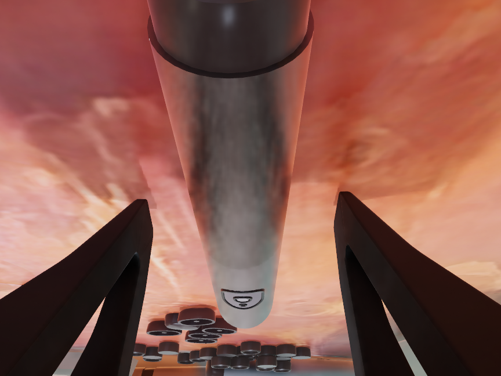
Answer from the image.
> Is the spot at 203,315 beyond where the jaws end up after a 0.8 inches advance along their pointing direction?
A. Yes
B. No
A.
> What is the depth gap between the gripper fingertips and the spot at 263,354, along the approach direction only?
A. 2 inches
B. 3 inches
B.
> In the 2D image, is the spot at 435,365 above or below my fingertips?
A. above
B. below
B.
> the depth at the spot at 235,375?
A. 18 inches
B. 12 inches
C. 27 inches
B.
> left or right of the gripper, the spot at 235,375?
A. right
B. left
B.
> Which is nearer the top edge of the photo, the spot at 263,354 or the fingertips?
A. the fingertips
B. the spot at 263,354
A.
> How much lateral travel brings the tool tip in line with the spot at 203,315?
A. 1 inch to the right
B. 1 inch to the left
B.
